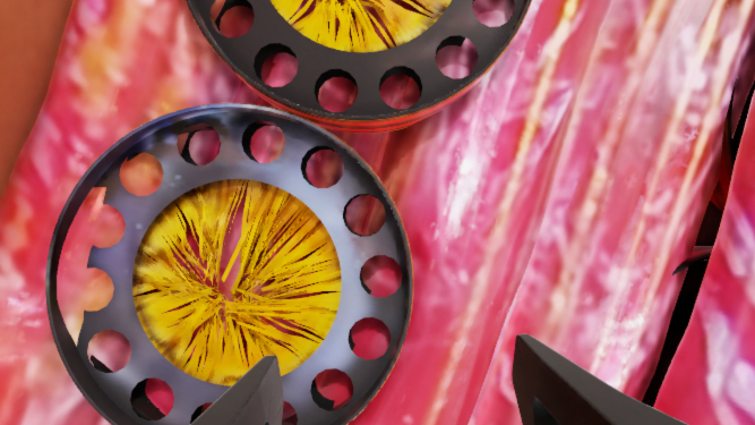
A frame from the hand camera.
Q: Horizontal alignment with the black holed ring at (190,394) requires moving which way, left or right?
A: left
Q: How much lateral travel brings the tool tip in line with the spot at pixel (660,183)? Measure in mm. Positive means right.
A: +142
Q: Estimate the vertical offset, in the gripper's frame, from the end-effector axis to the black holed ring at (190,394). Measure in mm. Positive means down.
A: +90
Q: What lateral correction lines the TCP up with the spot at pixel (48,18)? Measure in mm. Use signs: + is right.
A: -150
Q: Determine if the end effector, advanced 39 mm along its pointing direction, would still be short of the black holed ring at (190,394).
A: Yes
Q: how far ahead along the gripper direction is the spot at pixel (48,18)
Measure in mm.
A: 155
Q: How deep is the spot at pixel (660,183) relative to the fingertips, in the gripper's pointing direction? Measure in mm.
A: 130
